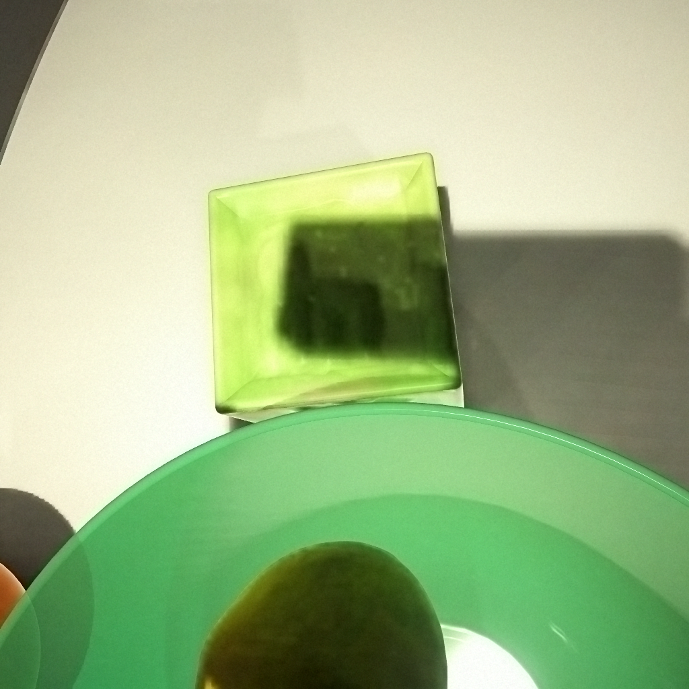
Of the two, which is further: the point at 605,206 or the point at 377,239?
the point at 605,206

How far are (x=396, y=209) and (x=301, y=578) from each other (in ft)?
0.272

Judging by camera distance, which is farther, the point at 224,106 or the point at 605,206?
the point at 224,106

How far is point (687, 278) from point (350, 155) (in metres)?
0.108

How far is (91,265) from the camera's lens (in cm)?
21.3

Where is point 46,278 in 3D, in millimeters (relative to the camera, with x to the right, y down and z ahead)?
(-104, -23, 215)

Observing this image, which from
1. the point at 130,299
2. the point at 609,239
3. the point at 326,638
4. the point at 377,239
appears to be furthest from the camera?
the point at 130,299

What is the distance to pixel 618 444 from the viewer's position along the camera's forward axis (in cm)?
16.8

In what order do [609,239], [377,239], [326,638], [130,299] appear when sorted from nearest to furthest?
[326,638], [377,239], [609,239], [130,299]

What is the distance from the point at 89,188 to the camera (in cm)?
22.0

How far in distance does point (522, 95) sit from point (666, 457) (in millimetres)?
117

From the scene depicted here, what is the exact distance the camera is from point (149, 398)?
0.648 feet

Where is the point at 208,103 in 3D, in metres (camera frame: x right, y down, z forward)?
(-0.048, -0.085, 0.218)

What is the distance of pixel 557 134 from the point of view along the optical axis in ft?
0.623

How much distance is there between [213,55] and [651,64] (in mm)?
146

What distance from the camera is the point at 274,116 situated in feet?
0.693

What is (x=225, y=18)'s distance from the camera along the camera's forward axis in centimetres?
22.4

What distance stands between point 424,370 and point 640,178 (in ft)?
0.339

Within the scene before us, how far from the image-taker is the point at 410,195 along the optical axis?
13.9 cm

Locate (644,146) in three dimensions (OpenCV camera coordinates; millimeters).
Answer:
(89, -59, 184)

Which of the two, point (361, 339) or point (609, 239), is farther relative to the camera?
point (609, 239)

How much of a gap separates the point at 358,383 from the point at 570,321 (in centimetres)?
7.9

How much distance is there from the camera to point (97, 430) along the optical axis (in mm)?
199
